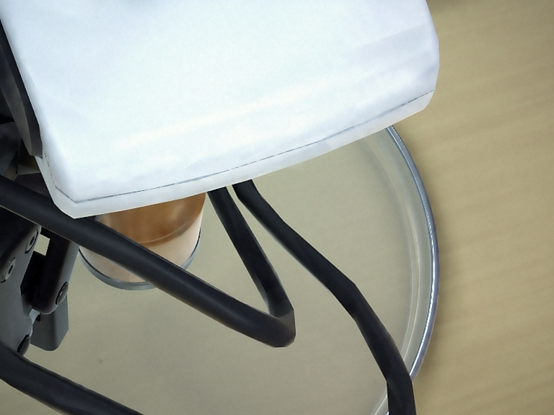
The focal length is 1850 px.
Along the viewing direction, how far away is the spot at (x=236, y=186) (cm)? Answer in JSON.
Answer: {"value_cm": 39.0}
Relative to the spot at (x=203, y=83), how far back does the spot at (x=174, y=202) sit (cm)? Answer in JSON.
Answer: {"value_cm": 20.0}
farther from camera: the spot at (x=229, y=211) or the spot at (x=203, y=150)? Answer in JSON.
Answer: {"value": "spot at (x=229, y=211)"}
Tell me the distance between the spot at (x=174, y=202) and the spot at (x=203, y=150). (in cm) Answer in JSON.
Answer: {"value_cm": 20.0}
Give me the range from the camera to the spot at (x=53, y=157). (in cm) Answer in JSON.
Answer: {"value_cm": 27.1}
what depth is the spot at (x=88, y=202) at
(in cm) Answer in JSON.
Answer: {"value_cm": 27.6}
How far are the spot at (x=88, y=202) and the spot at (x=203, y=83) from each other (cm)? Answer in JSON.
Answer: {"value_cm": 2.5}
